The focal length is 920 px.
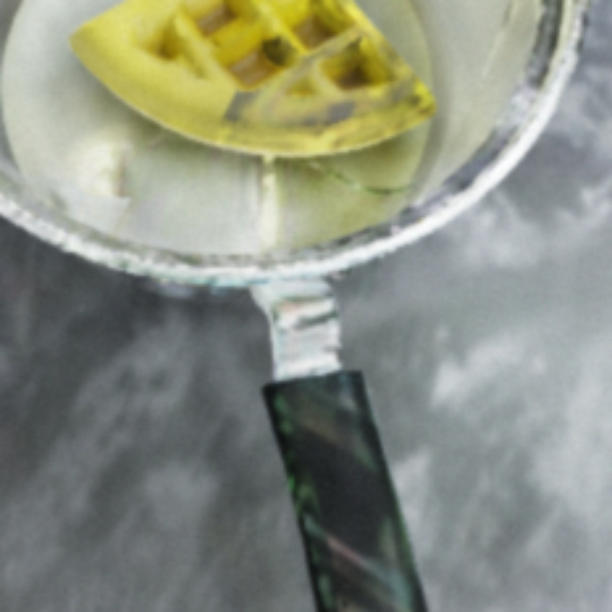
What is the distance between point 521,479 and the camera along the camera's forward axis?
300 millimetres

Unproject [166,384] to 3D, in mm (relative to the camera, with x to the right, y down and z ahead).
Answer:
(-44, 24, 291)

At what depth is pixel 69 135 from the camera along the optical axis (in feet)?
0.976

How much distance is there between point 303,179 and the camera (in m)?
0.304

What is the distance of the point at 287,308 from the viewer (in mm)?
206

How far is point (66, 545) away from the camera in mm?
279

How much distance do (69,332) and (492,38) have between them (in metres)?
0.157

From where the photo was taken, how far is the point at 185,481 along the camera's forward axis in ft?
0.941

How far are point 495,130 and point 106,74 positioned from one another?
12.4 cm

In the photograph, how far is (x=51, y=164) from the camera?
0.294 m

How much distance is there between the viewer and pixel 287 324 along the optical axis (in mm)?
204

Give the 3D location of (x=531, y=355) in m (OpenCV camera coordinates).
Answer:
(0.071, 0.014, 0.307)

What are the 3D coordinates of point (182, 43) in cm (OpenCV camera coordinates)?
(-3.8, -8.0, 26.9)

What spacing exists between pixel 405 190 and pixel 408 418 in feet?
0.236

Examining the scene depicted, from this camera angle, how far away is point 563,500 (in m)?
0.300
